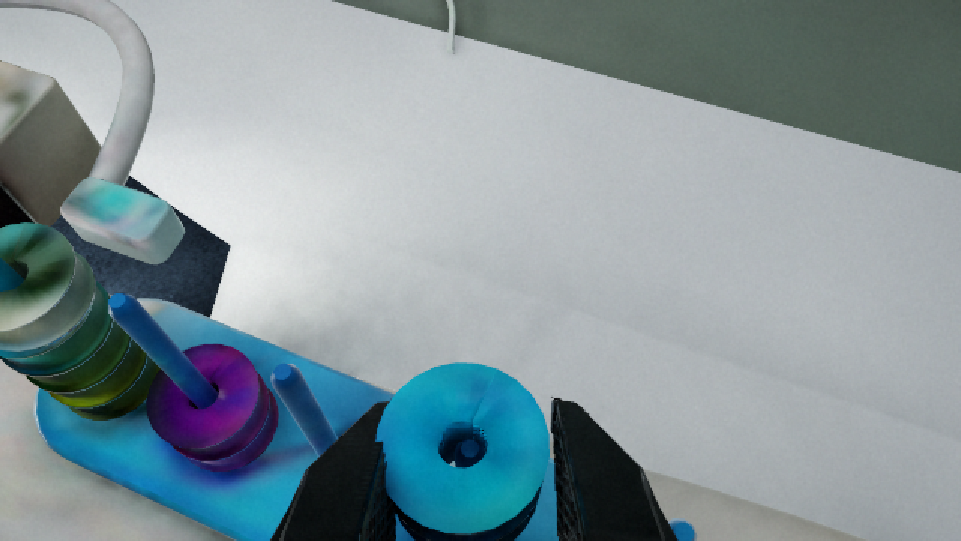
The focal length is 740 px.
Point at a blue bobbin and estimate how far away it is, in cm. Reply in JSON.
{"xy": [428, 483], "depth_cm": 8.5}
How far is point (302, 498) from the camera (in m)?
0.075
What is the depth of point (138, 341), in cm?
11.2
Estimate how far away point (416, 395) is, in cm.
9.0
